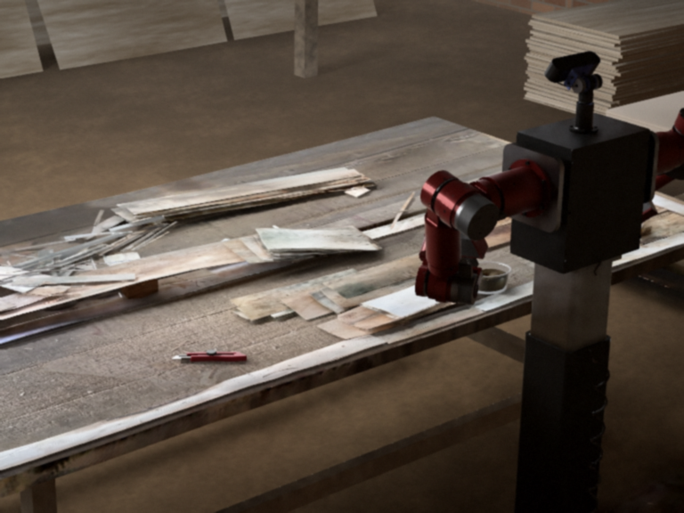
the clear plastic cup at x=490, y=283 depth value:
14.0 ft
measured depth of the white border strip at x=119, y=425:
11.6 ft
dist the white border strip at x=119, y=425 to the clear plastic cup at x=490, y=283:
4.0 ft
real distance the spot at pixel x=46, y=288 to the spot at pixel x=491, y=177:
4.2 ft
